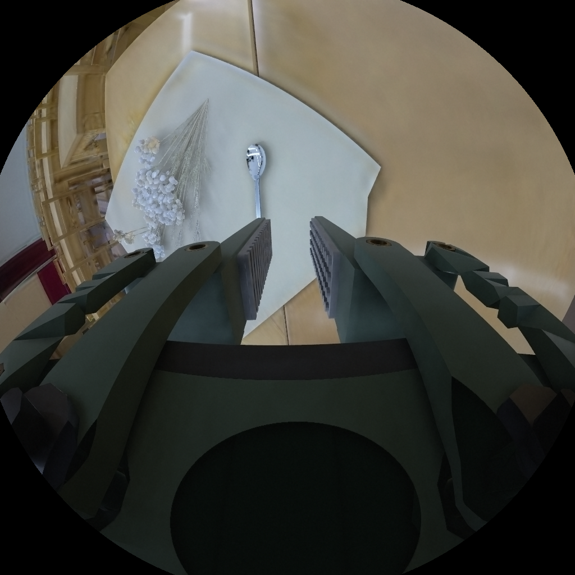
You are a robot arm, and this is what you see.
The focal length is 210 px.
Estimate the camera's range to the spoon at (259,159). Say it as you would aloud.
Two hundred seventeen millimetres.
Say the depth of the dried flowers at (153,144). Say it as you would aloud.
Two hundred twenty-six millimetres.
How far away does the spot at pixel (220,156) sit from the point where this was shot? Say it as you would aloud.
Two hundred thirty-four millimetres.
